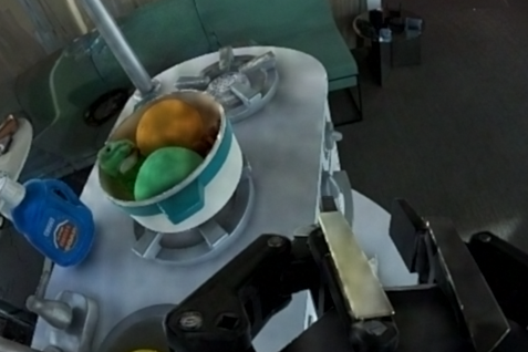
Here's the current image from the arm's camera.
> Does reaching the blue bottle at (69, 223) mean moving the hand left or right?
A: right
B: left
B
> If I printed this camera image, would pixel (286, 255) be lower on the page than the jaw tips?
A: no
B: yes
B
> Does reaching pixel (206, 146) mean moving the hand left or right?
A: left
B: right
A
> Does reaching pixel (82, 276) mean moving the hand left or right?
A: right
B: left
B
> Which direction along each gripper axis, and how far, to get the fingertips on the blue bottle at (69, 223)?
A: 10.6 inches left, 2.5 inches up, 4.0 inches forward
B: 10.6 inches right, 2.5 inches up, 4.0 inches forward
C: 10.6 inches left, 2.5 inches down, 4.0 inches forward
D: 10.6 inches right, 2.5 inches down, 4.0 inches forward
C
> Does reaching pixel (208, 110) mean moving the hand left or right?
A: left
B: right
A
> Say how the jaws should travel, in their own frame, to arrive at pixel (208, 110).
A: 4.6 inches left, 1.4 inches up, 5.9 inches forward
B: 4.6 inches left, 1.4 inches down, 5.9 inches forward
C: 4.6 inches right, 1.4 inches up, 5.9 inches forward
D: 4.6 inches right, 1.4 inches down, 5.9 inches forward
A
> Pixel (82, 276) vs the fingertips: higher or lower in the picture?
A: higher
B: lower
B
